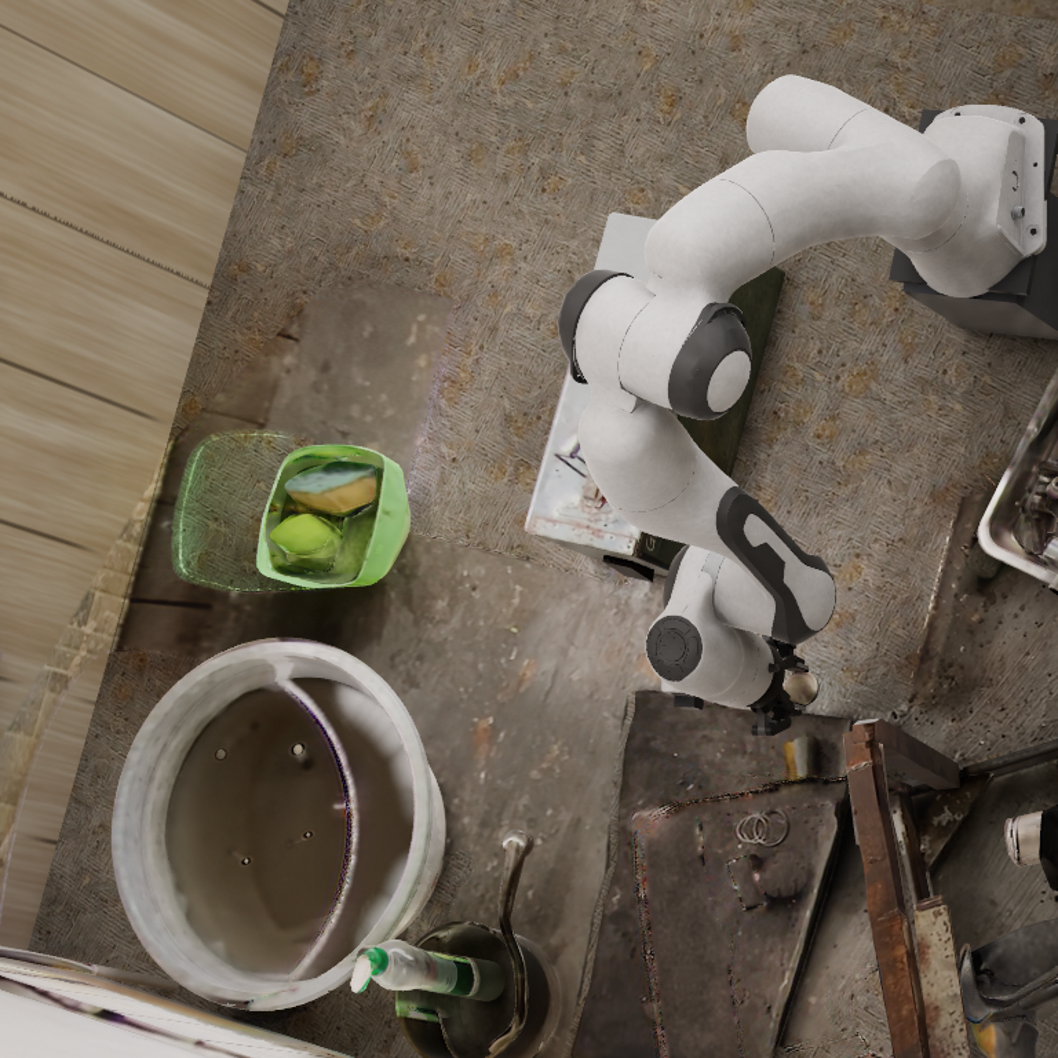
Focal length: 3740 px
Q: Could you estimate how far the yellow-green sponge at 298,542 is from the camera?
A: 15.6 feet.
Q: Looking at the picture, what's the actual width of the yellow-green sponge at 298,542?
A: 0.2 feet.
